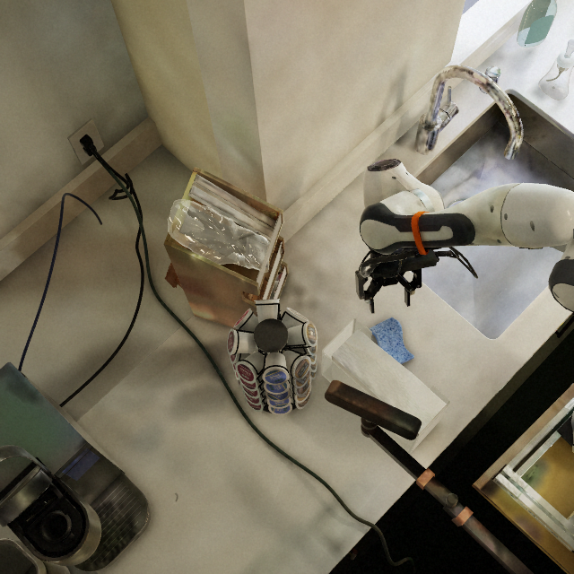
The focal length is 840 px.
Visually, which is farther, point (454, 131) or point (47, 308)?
point (454, 131)

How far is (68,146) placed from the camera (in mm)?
1886

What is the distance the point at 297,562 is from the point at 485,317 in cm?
78.0

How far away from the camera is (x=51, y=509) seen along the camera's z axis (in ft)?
4.984

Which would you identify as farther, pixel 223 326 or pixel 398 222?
pixel 223 326

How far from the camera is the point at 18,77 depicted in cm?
161.8

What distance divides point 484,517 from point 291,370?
4.261ft

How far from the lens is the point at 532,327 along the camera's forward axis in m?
1.921

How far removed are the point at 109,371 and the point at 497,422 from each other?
1.361m

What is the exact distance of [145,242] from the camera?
6.389 ft

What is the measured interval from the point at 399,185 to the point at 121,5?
0.645 meters

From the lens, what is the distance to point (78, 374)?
1913 millimetres

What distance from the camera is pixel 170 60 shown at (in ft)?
5.402

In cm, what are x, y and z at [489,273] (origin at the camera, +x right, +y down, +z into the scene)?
(51.9, -3.6, 215.8)

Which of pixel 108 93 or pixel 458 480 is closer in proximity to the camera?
pixel 108 93

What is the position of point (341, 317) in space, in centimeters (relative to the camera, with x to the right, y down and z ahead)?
(12.6, 7.0, 194.5)

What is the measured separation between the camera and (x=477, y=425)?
8.889 ft
